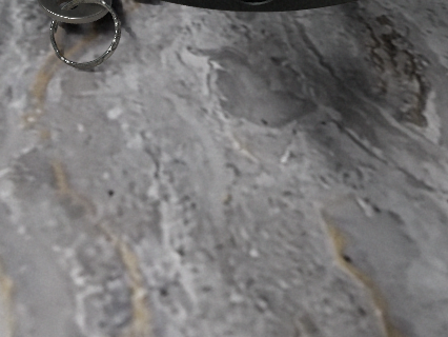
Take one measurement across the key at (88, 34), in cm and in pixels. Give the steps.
Real span ~ 1.9 cm
Endpoints: (49, 34), (120, 34)
Apparent span = 120 - 49 = 71 px
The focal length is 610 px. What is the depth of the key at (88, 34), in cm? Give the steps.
Depth = focal length * real span / apparent span = 610 * 1.9 / 71 = 16.3 cm
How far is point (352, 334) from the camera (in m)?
0.118
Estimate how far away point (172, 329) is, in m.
0.117
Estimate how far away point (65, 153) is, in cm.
14.0
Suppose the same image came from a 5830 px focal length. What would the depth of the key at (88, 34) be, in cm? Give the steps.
Depth = focal length * real span / apparent span = 5830 * 1.9 / 71 = 156.0 cm
